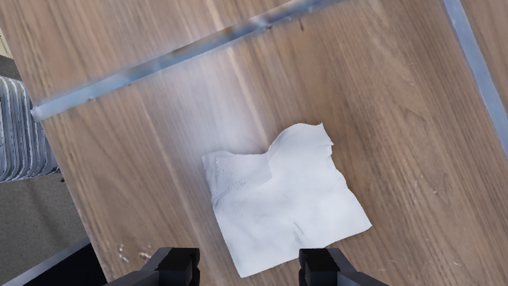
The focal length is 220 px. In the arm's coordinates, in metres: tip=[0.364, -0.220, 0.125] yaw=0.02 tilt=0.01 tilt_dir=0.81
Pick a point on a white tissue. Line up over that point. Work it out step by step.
White tissue: pixel (313, 195)
Where the gripper would land: (251, 185)
Offset right in the image ≈ 0.068 m
Offset up in the image ≈ -0.010 m
Image right, in the arm's axes = (cos(yaw), sin(yaw)) = (cos(0.02), sin(0.02)) = (1.000, 0.020)
Image up, in the arm's axes = (-sin(yaw), cos(yaw)) = (-0.020, 1.000)
Move = offset right × image right + offset up × image up = 0.068 × (1.000, 0.020) + (-0.010) × (-0.020, 1.000) = (0.068, -0.009) m
Goal = tip + move = (0.364, -0.220) + (0.068, -0.009) = (0.432, -0.229) m
Distance to move = √(0.068² + (-0.009)²) = 0.069 m
Lined up to begin with (within 0.02 m)? 0.069 ≥ 0.02, so no
